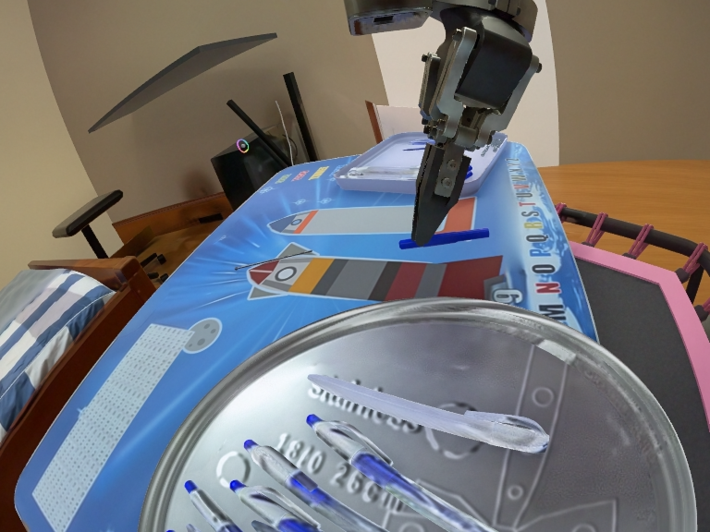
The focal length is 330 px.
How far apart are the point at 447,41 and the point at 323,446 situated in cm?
22.9

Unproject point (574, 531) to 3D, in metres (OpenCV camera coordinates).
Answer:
(0.086, 0.105, 0.080)

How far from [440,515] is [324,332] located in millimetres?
132

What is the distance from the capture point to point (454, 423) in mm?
131

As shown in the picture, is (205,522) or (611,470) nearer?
(611,470)

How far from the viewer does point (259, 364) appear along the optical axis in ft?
0.64

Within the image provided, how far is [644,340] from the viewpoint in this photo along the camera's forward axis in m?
0.32

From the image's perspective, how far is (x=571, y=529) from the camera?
0.08 metres

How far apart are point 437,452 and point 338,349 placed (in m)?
0.09

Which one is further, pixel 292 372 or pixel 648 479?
pixel 292 372

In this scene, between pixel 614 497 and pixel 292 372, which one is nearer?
pixel 614 497

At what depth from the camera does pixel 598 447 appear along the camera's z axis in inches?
4.09

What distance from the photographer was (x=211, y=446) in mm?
156

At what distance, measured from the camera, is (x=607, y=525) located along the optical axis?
0.246 feet

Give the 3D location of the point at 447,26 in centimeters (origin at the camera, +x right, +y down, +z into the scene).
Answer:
(5.1, -13.2, 14.5)

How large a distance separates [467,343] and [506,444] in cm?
6.7

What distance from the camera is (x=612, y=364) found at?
0.12 m
